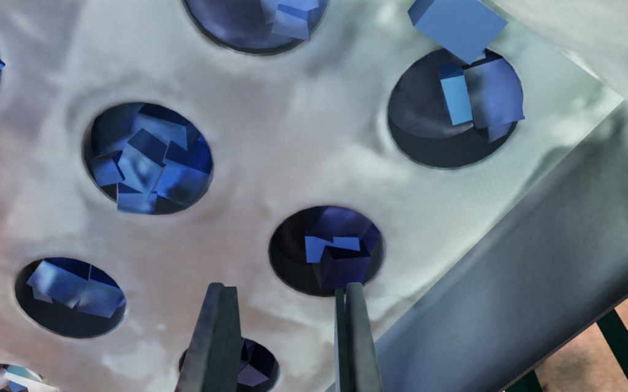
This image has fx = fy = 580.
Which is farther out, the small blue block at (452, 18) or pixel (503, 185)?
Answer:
pixel (503, 185)
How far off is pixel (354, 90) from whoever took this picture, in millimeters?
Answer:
approx. 142 millimetres
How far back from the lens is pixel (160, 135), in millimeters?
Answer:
approx. 152 millimetres
